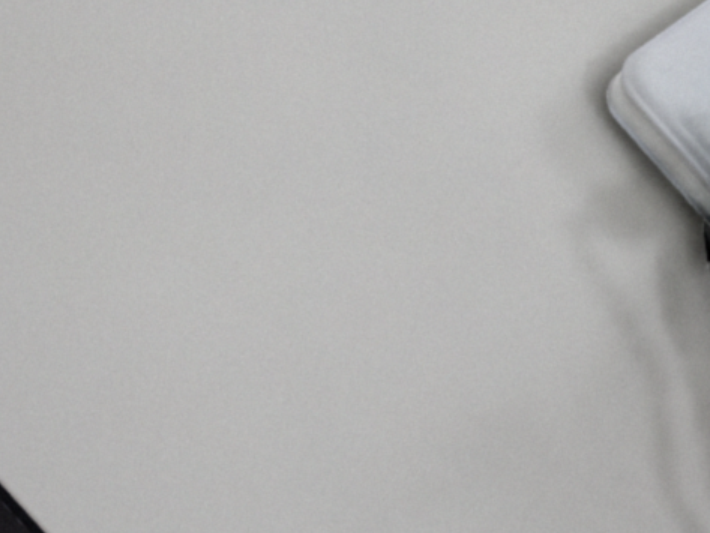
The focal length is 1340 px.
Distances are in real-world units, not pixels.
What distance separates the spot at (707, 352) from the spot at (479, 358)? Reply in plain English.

~9.1 centimeters

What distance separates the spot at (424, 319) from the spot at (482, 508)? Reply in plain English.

~7.3 centimeters

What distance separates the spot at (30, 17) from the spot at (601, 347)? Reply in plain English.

~25.1 centimeters

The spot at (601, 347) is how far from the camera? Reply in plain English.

Somewhere near 50.4 centimeters.

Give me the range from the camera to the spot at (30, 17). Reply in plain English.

Around 52.1 centimeters.

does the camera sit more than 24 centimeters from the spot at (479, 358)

yep

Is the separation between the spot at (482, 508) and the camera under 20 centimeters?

nope

